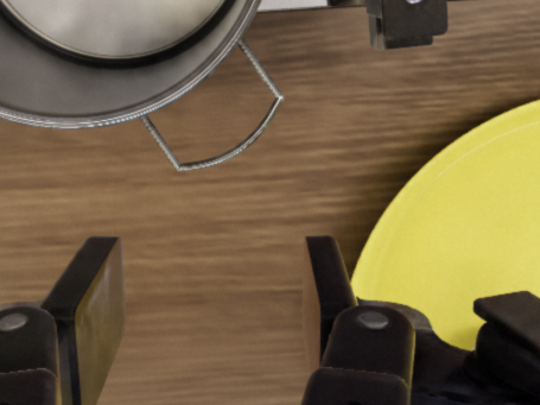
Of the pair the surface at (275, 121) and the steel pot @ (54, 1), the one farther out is the surface at (275, 121).
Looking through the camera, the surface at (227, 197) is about 0.28 meters away.
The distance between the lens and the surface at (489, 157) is 0.27 meters.
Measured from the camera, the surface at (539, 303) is 0.11 meters away.
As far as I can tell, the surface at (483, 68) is 0.27 meters from the camera.
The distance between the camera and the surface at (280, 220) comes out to 0.28 meters.
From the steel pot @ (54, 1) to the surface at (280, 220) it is 0.11 meters.
